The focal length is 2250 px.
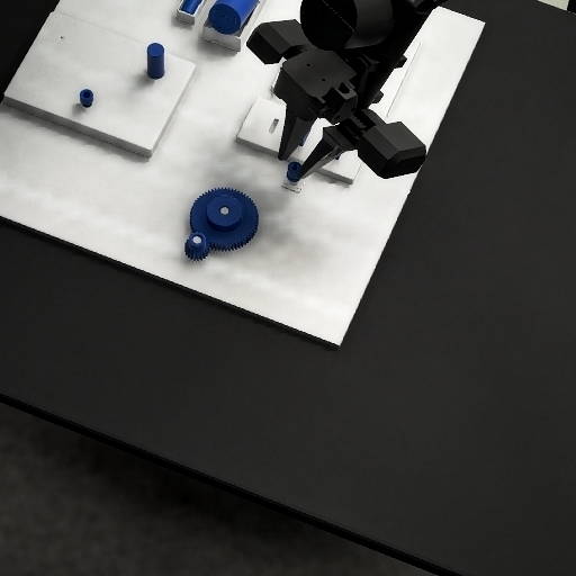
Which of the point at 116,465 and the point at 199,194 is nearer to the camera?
the point at 199,194

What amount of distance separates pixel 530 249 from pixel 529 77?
191 millimetres

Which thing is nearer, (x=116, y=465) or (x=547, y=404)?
(x=547, y=404)

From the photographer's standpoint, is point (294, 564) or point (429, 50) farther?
point (294, 564)

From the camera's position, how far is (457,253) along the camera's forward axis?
2.04 meters

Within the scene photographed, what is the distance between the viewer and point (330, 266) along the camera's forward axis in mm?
2024

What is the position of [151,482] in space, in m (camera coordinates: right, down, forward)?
(-0.171, 0.242, 2.807)

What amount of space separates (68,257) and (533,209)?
0.43 meters

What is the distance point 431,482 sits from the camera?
1.93m

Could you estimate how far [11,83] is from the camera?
6.850ft

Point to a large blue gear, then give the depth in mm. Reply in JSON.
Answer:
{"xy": [225, 234], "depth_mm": 2023}

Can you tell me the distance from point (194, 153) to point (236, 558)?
0.82 meters

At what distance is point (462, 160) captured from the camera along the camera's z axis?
209.4cm

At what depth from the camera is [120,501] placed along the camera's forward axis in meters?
2.79

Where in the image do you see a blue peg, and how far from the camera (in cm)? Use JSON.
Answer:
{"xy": [159, 63], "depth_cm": 207.8}

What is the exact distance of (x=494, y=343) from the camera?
2000mm

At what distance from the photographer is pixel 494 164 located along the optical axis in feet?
6.87

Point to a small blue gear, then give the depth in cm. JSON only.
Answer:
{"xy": [191, 249], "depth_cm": 201.0}

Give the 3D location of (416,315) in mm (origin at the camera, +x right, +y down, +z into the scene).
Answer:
(115, 25, 2010)

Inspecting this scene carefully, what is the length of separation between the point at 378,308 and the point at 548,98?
0.29m
